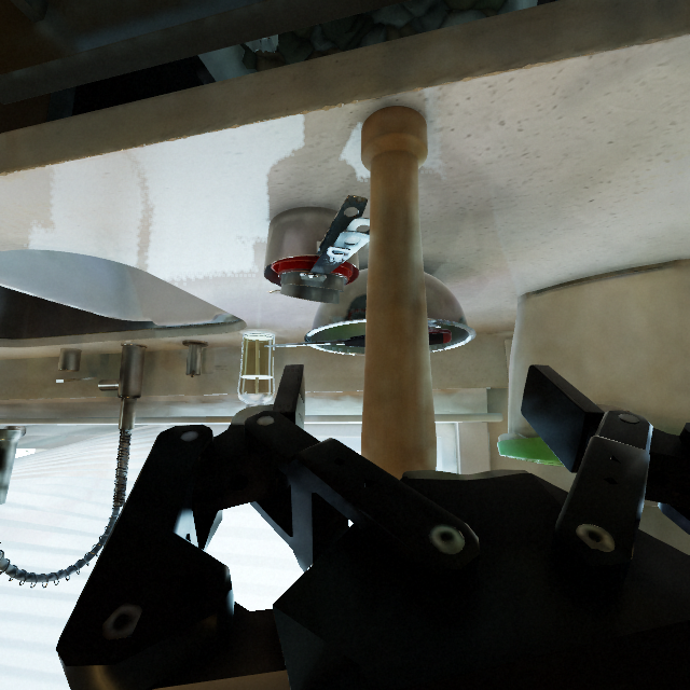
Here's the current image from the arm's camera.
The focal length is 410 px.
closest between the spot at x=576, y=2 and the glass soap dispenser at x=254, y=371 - the spot at x=576, y=2
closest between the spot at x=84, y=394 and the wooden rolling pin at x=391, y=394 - the wooden rolling pin at x=391, y=394
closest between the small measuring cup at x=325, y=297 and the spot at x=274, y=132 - the spot at x=274, y=132
